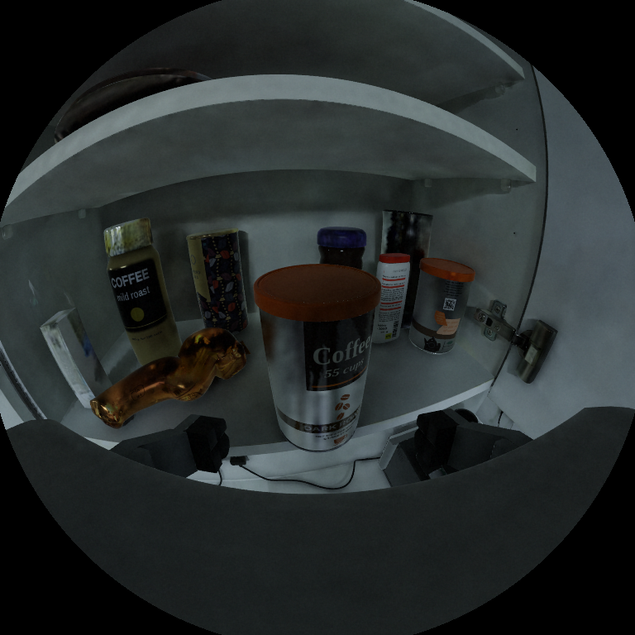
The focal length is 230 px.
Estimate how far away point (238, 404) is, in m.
0.210
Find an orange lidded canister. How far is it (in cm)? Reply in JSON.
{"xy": [449, 304], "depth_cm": 24.3}
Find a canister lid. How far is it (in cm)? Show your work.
Pixel: (302, 289)
Endpoints: (254, 292), (381, 292)
Size in the image = 381 - 254 = 127 px
Physical size ≈ 6.7 cm
Depth = focal length * physical size / size in the image = 230 * 6.7 / 127 = 12.1 cm
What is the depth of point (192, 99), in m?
0.066
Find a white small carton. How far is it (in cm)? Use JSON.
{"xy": [62, 346], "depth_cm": 12.6}
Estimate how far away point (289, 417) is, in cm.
14.9
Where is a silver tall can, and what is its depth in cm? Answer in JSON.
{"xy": [329, 360], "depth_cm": 11.8}
